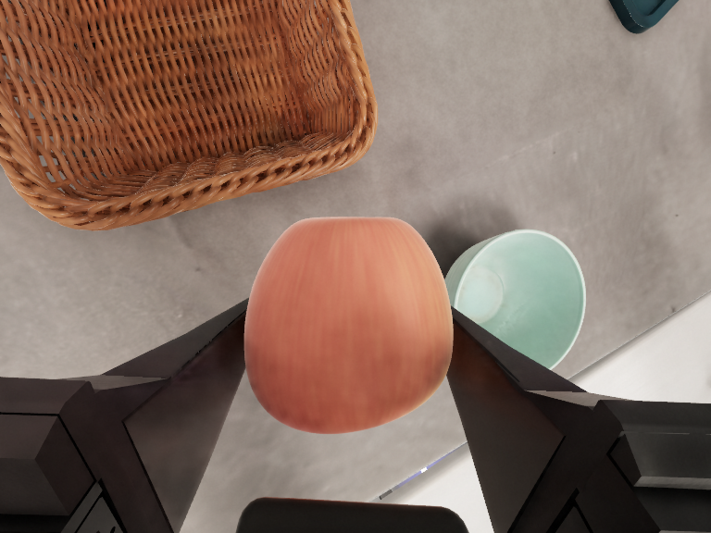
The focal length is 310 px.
<question>I need to know: is the surface at (594, 336) nearer the camera than the brown wicker basket @ (234, 153) is?
(A) Yes
(B) No</question>
<answer>(B) No</answer>
<question>How far is the surface at (62, 135) from the brown wicker basket @ (234, 153)?
(A) 2.1 in
(B) 3.6 in</question>
<answer>(B) 3.6 in</answer>
<question>The surface at (62, 135) vs the surface at (397, 173): is the first one nearer the camera?
(A) No
(B) Yes</question>
<answer>(B) Yes</answer>
<question>whats closer to the camera the surface at (555, 246) or the surface at (700, 96)
(A) the surface at (555, 246)
(B) the surface at (700, 96)</question>
<answer>(A) the surface at (555, 246)</answer>
<question>What is the range offset of the surface at (664, 221) behind the surface at (477, 193)?
(A) 1.5 in
(B) 2.3 in</question>
<answer>(B) 2.3 in</answer>
<question>Please give distance of the surface at (594, 336) from the surface at (397, 173).
(A) 11.1 in
(B) 6.4 in</question>
<answer>(A) 11.1 in</answer>
<question>how far away is the surface at (700, 96) from the surface at (664, 221)
(A) 5.6 in
(B) 1.3 in
(C) 2.7 in
(D) 11.4 in</question>
<answer>(A) 5.6 in</answer>
<question>how far the surface at (477, 193) from the surface at (555, 246)
(A) 4.7 in
(B) 10.4 in
(C) 3.1 in
(D) 7.0 in</question>
<answer>(C) 3.1 in</answer>
